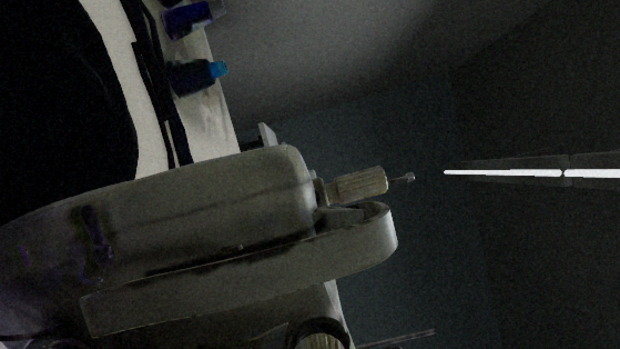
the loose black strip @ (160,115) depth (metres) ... 0.501
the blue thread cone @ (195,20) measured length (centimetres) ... 13.1
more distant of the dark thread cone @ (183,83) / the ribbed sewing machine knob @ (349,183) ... dark thread cone
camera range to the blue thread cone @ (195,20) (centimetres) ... 63.3
